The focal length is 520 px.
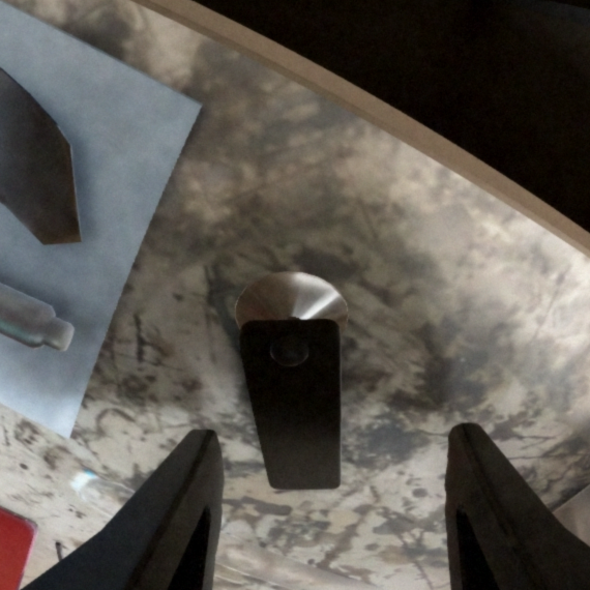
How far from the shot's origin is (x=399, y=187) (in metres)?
0.08

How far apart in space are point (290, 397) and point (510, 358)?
0.147 feet

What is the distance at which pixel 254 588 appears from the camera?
0.557 feet

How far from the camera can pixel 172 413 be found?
112 mm

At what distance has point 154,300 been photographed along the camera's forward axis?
0.09 m

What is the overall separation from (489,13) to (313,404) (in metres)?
0.80

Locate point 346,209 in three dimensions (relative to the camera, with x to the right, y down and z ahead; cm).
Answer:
(0.8, -1.3, 8.1)

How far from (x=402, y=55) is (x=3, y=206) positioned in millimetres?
773

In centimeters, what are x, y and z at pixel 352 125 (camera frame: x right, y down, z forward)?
(0.8, -2.5, 7.3)

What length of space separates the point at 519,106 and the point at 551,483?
2.603 feet

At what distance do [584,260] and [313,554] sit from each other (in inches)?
4.67

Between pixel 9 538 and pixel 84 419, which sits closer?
pixel 84 419

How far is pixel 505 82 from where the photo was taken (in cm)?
74.2

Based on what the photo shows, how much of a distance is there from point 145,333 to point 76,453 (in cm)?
5.3

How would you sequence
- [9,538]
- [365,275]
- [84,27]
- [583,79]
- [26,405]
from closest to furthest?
1. [84,27]
2. [365,275]
3. [26,405]
4. [9,538]
5. [583,79]

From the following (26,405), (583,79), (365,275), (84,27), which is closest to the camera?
(84,27)

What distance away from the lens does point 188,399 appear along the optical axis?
10.8cm

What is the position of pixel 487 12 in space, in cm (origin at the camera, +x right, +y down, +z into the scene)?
(30.2, -43.0, 67.8)

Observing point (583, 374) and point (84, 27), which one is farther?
point (583, 374)

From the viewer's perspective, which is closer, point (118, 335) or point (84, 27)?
point (84, 27)

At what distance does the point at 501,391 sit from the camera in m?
0.10

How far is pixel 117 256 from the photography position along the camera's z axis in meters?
0.09

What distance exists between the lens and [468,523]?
0.281ft
